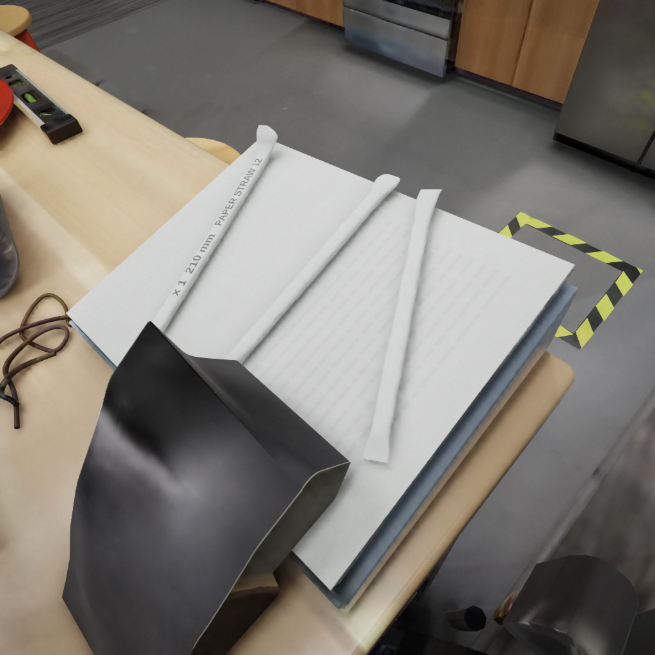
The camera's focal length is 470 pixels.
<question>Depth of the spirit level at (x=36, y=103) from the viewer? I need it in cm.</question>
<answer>58.5</answer>
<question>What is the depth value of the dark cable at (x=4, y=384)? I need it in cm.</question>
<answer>34.2</answer>
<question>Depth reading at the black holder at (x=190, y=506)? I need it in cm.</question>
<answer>18.8</answer>
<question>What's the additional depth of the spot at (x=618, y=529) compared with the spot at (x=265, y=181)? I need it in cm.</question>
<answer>79.0</answer>
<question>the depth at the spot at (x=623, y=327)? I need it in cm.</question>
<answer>151.1</answer>
